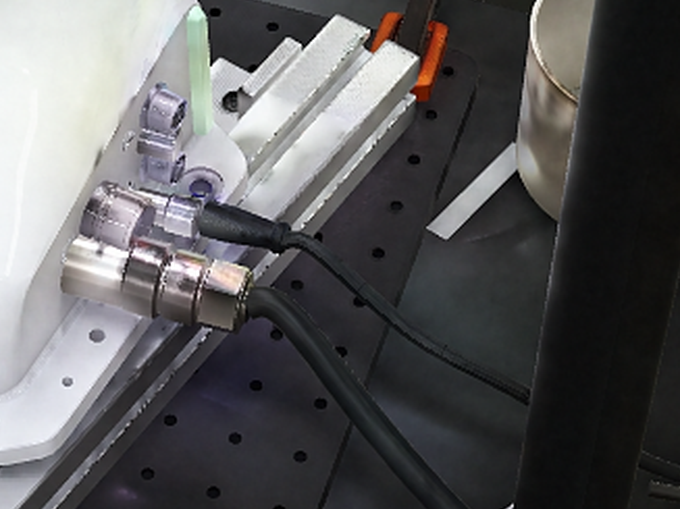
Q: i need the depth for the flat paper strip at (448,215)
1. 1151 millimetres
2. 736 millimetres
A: 1
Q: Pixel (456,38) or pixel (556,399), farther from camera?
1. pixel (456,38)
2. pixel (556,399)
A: 1
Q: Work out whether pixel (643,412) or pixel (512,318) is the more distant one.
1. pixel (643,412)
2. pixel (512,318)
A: 2
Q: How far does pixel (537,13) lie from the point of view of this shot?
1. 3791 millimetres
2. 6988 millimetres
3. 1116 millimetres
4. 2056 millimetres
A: 3
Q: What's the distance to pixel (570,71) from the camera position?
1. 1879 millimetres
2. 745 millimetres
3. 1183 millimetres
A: 3
